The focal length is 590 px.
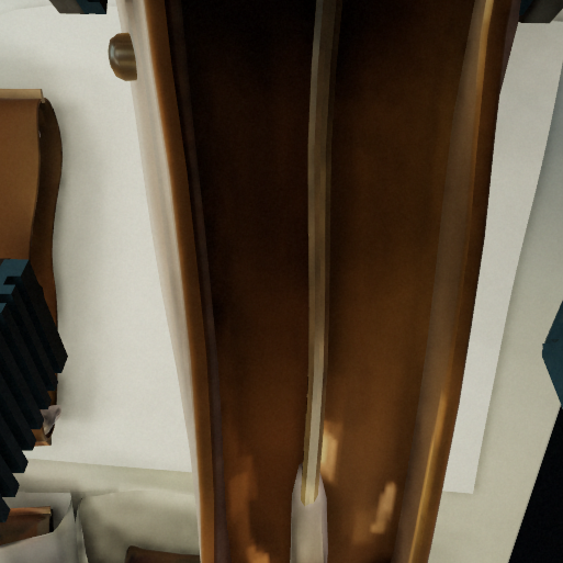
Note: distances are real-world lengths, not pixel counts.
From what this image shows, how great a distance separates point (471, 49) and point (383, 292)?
0.158ft

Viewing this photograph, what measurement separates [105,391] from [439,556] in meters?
0.391

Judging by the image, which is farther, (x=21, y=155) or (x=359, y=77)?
(x=21, y=155)

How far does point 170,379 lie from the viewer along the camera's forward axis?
578mm

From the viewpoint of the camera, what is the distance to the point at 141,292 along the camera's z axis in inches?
21.62

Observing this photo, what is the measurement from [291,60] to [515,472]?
1.919ft

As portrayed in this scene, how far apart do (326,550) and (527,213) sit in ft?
1.398

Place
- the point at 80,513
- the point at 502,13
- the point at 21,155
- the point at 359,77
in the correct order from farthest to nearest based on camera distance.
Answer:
the point at 80,513 → the point at 21,155 → the point at 359,77 → the point at 502,13

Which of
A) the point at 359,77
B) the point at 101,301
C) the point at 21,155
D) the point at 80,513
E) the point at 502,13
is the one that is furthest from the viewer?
the point at 80,513

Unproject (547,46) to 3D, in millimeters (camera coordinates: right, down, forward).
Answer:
(204, -180, 447)

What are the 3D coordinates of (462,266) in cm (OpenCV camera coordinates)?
(3.0, -0.3, 9.7)

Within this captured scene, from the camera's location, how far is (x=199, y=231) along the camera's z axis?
0.092m

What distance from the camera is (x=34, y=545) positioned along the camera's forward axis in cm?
57.2

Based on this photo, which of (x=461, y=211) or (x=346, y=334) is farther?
(x=346, y=334)

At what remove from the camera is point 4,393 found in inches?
3.51

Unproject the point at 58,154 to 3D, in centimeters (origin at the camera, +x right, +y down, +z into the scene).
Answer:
(-18.6, -10.7, 50.1)

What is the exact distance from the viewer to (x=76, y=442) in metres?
0.613

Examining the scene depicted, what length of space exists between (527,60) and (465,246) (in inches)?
16.67

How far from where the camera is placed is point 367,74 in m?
0.102

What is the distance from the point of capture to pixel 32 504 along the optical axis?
2.104 feet

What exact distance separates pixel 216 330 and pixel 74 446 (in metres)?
0.553

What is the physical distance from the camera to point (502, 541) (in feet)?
2.024

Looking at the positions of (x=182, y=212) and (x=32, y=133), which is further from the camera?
(x=32, y=133)
